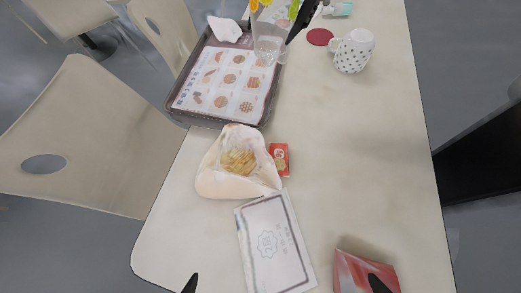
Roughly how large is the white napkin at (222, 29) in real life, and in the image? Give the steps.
Real size ≈ 10.5 cm
Opposite edges: (210, 28), (242, 32)
Size in the image = √((242 − 210)² + (32 − 28)²) = 32 px
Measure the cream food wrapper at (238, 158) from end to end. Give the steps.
Real size ≈ 16.1 cm
Opposite edges: (238, 123), (238, 198)
Size in the image = 198 − 123 = 75 px
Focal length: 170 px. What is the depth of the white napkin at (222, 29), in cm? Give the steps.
Distance from the camera = focal length × real size ÷ size in the image = 170 × 10.5 ÷ 32 = 55.8 cm
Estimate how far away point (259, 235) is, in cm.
33.5
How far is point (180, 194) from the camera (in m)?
0.379
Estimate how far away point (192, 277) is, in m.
0.097
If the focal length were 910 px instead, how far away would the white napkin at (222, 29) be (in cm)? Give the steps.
Distance from the camera = focal length × real size ÷ size in the image = 910 × 10.5 ÷ 32 = 298.6 cm
